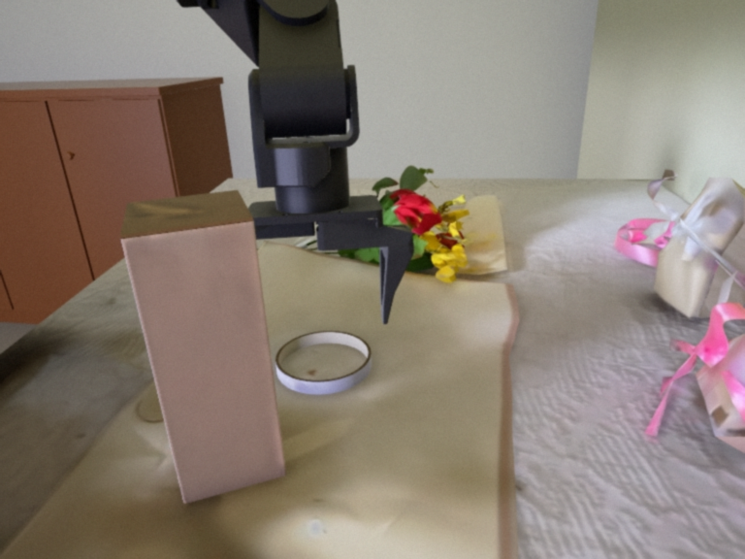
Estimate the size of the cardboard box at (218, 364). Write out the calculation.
Actual size ≈ 17.9 cm
Edge pixels: (179, 197), (248, 486)
Size in pixels = sqrt((248 - 179)^2 + (486 - 197)^2) = 297 px
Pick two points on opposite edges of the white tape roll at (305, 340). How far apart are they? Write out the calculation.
Actual size ≈ 7.9 cm
Edge pixels: (275, 362), (371, 362)
Size in pixels = 371 - 275 = 96 px
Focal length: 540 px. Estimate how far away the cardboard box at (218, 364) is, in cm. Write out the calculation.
Depth = focal length * actual size / size in pixels = 540 * 17.9 / 297 = 32.5 cm
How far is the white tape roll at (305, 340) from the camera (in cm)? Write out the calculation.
Depth = focal length * actual size / size in pixels = 540 * 7.9 / 96 = 44.4 cm
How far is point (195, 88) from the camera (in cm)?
183.3
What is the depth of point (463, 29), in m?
1.808
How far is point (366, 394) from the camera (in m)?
0.421
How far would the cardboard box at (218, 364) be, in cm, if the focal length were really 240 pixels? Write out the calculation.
Depth = focal length * actual size / size in pixels = 240 * 17.9 / 297 = 14.5 cm
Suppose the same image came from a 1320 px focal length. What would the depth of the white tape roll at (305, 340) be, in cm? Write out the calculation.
Depth = focal length * actual size / size in pixels = 1320 * 7.9 / 96 = 108.6 cm
